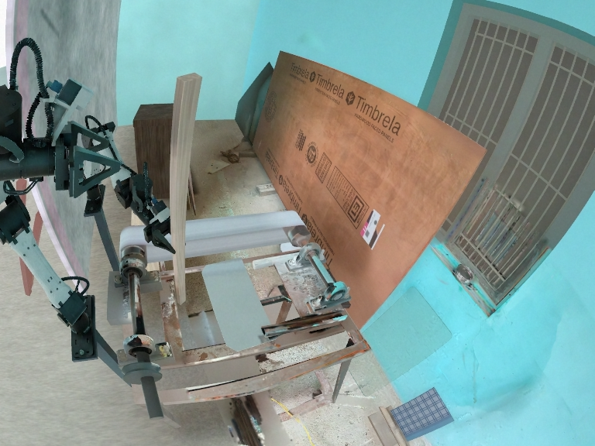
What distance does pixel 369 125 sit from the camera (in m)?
1.45

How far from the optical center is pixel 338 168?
5.728ft

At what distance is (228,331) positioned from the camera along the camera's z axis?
32.27 inches

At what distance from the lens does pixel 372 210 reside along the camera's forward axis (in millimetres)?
1482

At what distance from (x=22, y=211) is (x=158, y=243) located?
386mm

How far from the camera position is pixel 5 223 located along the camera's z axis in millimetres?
299

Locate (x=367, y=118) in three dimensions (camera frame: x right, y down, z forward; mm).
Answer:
(416, -619, 1456)

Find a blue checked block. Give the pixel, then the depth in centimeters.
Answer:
(417, 409), 114.2 centimeters

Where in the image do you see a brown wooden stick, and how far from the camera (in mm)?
(180, 154), 413 mm

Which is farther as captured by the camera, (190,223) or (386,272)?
(386,272)

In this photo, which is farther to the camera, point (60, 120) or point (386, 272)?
point (386, 272)

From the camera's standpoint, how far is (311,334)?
895 mm

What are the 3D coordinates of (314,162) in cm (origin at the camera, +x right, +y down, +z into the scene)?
(13.0, -46.7, 202.6)

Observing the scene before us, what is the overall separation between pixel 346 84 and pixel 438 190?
39.07 inches

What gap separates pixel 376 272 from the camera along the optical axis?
146.3cm

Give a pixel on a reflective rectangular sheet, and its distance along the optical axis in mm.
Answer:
[235, 306], 899 mm

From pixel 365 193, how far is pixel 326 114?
71.8cm

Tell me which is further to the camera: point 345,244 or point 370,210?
point 345,244

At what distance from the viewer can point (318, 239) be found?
2018 mm

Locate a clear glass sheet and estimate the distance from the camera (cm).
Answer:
[389,357], 128.2 cm

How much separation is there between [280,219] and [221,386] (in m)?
0.68

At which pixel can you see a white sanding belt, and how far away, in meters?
[204, 232], 0.946 meters
